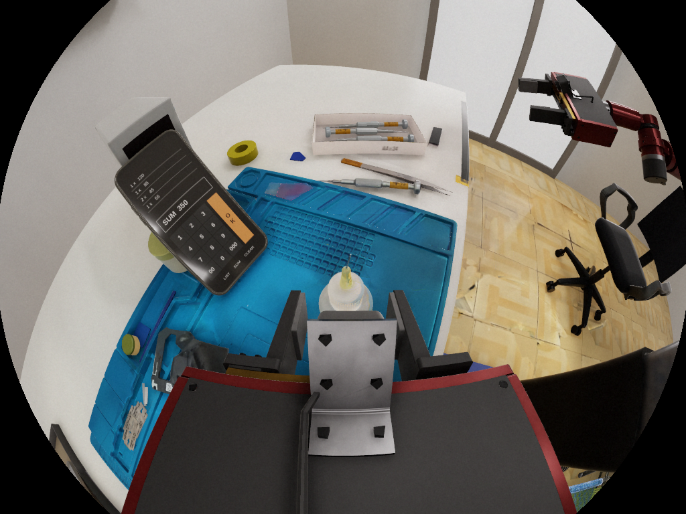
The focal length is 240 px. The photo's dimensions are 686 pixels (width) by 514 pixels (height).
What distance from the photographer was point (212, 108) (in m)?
0.46

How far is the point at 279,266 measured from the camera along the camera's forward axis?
232 mm

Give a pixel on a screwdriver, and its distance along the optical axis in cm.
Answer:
[364,130], 34.2 cm

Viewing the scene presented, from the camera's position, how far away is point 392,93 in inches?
18.24

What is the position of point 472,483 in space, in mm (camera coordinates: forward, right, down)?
(42, 40, 70)

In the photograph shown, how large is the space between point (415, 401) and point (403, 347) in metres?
0.05

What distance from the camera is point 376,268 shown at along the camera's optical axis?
230 millimetres

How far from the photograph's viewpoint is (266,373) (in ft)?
0.30

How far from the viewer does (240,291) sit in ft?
0.71

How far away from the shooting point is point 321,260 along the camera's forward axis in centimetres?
23.5

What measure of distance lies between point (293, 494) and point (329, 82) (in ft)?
2.27

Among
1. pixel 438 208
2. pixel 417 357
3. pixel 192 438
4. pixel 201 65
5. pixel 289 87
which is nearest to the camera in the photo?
pixel 192 438

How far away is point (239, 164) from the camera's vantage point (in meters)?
0.32

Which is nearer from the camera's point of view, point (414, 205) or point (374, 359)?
point (374, 359)

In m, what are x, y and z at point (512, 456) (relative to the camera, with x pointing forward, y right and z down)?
(0.046, 0.058, 0.068)

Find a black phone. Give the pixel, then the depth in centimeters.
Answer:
(185, 212), 18.2 centimeters

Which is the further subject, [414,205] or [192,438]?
[414,205]

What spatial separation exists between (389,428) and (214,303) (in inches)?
8.04

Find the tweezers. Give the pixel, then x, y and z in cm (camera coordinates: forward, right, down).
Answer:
(431, 185), at (28.4, 11.4, -9.2)

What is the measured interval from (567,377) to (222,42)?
2.08m
